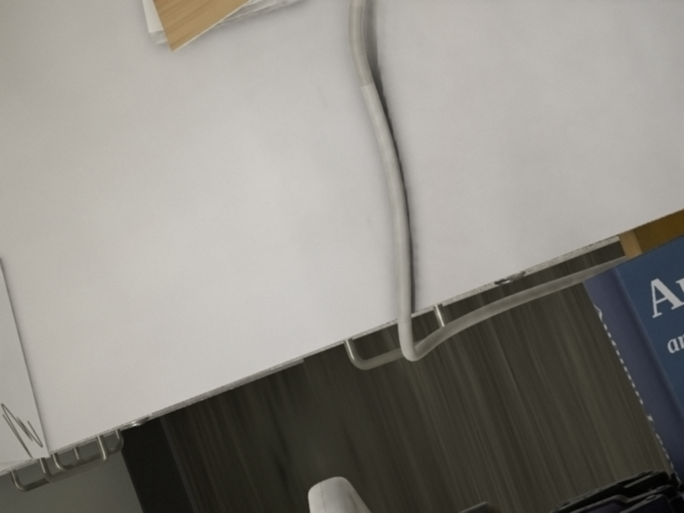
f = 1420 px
[request] I'd like the distance from the camera to the surface at x=31, y=210.
A) 123.7cm
B) 36.5cm
C) 67.2cm
[reply] A)
[request] Tell me which of the surface at x=51, y=83 and the surface at x=464, y=273 sits nearer to the lens.
A) the surface at x=464, y=273
B) the surface at x=51, y=83
[reply] A)
[request] Work out how far the surface at x=211, y=246 is from the power cord seen at x=399, y=211.
A) 19.2cm
B) 2.0cm
C) 9.0cm
D) 4.2cm
[reply] A)
[request] Give the 3D distance separating the surface at x=345, y=416 and the surface at x=292, y=344.
A) 32.5cm
B) 114.8cm
C) 49.5cm
D) 75.4cm
[reply] B)
[request] What's the camera's distance to the power cord seen at x=399, y=211?
A) 67.3cm
B) 98.4cm
[reply] B)
